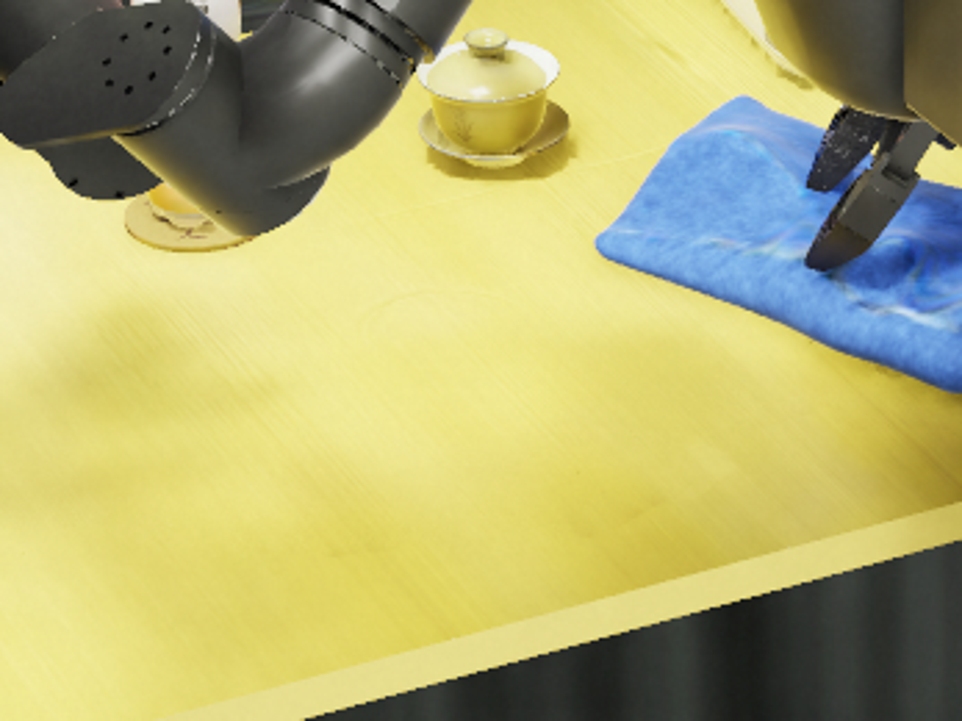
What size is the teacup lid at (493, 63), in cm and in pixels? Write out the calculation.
Physical size ≈ 6.3 cm
Edge pixels: (438, 63), (535, 63)
Size in pixels = 535 − 438 = 97 px
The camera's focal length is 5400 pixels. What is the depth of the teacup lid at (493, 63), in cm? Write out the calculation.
Depth = focal length × physical size / size in pixels = 5400 × 6.3 / 97 = 350.7 cm
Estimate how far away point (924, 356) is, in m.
3.227
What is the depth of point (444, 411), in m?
3.214
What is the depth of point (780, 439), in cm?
318.4
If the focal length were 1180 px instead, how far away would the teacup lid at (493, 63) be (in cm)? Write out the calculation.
Depth = focal length × physical size / size in pixels = 1180 × 6.3 / 97 = 76.6 cm
